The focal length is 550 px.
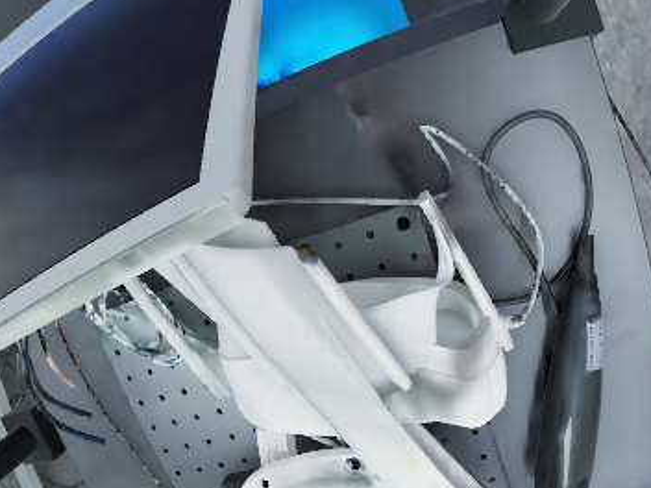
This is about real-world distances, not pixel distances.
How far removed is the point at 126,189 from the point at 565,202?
13.72 inches

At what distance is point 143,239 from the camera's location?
89 millimetres

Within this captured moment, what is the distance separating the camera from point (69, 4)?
30.3 cm

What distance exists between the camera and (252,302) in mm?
318

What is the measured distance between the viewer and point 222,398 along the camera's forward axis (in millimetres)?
374

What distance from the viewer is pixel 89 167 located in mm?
119

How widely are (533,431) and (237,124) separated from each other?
16.08 inches

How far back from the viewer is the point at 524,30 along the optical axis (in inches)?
13.94

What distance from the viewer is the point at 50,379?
0.515 metres

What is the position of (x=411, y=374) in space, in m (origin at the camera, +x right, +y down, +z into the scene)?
(0.050, 0.077, 0.318)

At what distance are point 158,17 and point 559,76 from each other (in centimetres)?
29.7

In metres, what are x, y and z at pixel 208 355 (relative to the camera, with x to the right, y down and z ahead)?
(-0.100, 0.092, 0.451)

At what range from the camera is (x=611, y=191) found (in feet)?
1.206

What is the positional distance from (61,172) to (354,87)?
0.299m

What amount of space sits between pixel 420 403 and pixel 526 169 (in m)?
0.186

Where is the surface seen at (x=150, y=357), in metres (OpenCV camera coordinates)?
(-0.148, 0.092, 0.442)

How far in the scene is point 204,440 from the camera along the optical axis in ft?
1.540

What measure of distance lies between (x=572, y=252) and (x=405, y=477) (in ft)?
0.665
